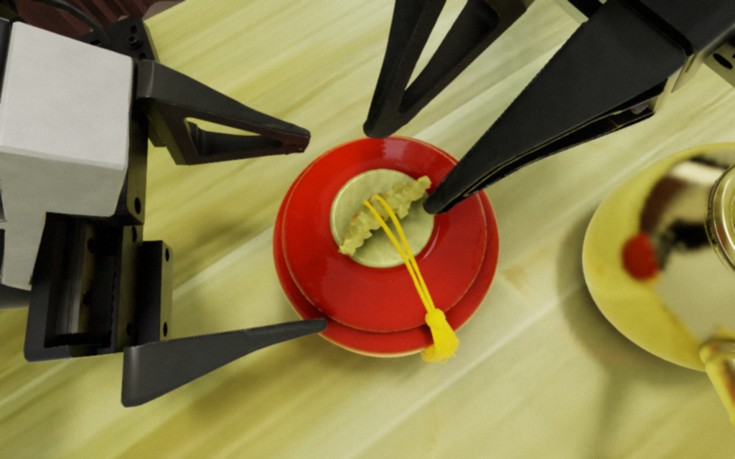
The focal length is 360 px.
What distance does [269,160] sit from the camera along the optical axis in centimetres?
31.4

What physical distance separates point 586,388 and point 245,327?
0.244 metres

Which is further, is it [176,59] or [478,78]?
[176,59]

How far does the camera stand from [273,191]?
30.5 cm

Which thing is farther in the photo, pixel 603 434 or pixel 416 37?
pixel 603 434

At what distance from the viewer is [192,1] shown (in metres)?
0.376

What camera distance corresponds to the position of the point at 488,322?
0.263 meters

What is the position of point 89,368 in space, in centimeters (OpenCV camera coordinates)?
(-20.8, 10.4, 27.1)

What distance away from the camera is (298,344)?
0.875ft

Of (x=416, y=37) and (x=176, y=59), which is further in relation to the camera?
(x=176, y=59)

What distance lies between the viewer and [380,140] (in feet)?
0.623

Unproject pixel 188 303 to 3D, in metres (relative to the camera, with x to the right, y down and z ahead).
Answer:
(-0.139, 0.058, 0.281)

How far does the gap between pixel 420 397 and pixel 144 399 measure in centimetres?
18.2

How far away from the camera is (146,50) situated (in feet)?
1.064

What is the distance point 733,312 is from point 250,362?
0.917 ft

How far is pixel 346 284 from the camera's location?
6.43 inches

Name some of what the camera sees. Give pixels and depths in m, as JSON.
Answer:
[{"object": "red tea caddy lid", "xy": [417, 262], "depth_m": 0.162}, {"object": "gold teapot", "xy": [673, 240], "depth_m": 0.183}]

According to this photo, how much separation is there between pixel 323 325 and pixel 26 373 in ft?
0.886
